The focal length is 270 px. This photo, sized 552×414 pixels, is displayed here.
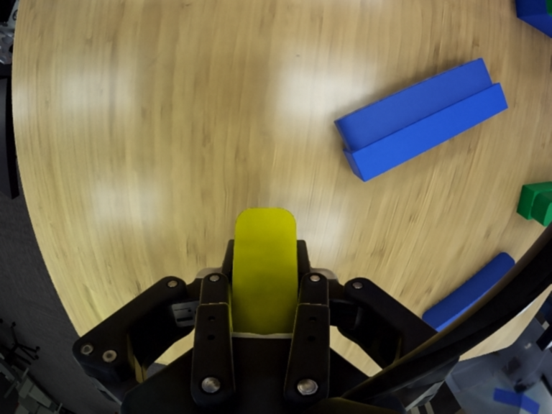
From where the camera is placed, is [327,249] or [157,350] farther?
[327,249]

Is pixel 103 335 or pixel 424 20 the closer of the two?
pixel 103 335

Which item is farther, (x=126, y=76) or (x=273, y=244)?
(x=126, y=76)

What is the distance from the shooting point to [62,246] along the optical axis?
21.3 centimetres

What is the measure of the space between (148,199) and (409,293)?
0.848ft

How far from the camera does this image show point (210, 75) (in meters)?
0.155

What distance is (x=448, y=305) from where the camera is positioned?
0.231 meters

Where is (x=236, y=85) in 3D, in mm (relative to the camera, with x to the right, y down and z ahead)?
(-25, -79, 159)

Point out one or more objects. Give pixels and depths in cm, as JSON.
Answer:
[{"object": "long blue block", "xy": [461, 97], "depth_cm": 13.2}]

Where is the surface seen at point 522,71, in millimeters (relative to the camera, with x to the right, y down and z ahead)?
(220, -121, 141)

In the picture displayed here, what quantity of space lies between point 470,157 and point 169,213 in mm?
252

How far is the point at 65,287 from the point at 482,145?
458mm

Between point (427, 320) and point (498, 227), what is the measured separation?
0.126 m

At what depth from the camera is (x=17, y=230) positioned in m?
1.110

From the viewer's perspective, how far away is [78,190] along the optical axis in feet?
0.615

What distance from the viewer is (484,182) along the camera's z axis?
0.187m

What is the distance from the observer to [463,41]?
0.454 feet

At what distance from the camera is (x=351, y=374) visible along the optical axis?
6.7cm
